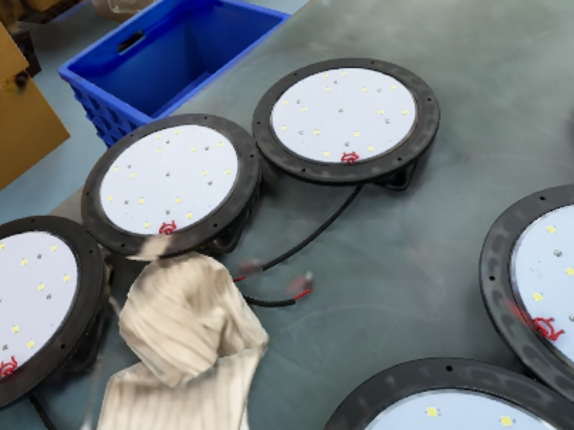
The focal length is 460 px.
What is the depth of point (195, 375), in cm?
38.0
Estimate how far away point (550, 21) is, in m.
0.609
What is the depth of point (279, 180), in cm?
52.3
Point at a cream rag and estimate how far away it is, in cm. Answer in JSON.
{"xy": [186, 322], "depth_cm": 39.7}
